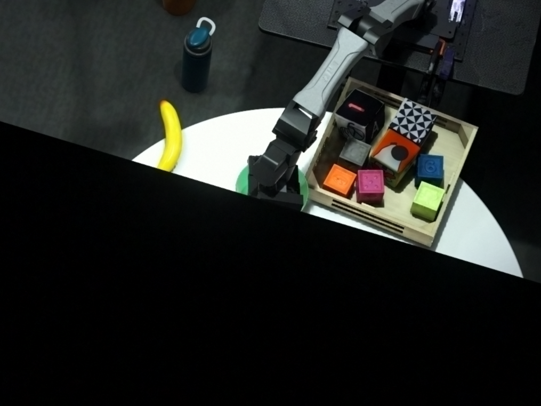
Query: Estimate how far from the lens the point at column 446, row 198 is. I need it in m. Roughly is fine.
Result: 4.3 m
Query: Camera-to-magenta block near column 371, row 191 range? I need it in m. Roughly is fine.
Result: 4.3 m
Query: distance camera the drinking bottle near column 193, row 63
I need it in m. Roughly is fine.
Result: 5.1 m
Query: Given 3 m, is the large cube near column 354, row 113 nearer the camera than that?
Result: no
Query: Compare the point at column 532, row 193 with the orange-red picture block near column 400, row 154: which one is closer to the camera?
Result: the orange-red picture block near column 400, row 154
Query: Tell which is farther away: the lime green block near column 427, row 203 or the point at column 234, row 79.
Result: the point at column 234, row 79
Query: I want to know how far the drinking bottle near column 193, row 63 is from the point at column 234, row 79. I need it in m. Roughly is fine.
Result: 0.2 m
Query: depth from camera for the point at column 59, row 332
I need it in m. Roughly is fine.
Result: 2.8 m
